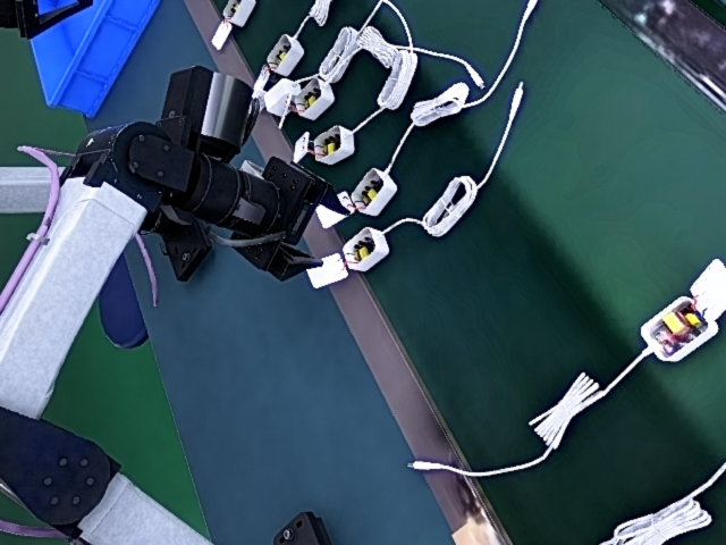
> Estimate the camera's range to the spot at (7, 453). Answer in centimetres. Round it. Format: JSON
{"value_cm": 49}
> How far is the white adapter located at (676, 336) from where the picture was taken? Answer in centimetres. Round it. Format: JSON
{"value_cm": 59}
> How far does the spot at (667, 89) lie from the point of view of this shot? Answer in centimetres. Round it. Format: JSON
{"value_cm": 63}
